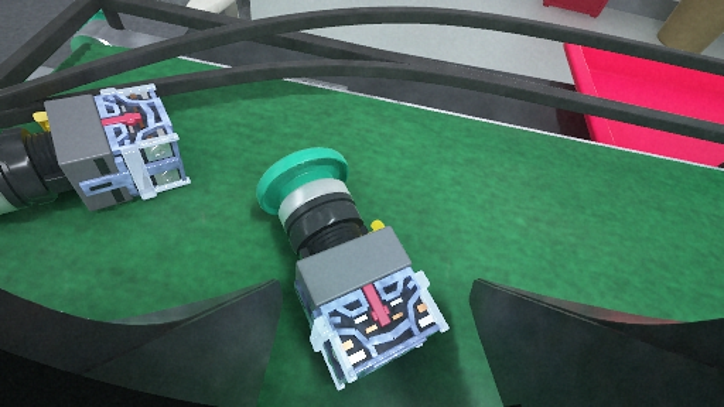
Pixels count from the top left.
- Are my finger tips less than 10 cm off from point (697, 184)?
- Nope
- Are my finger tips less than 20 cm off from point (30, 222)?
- Yep
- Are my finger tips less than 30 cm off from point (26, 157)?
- Yep
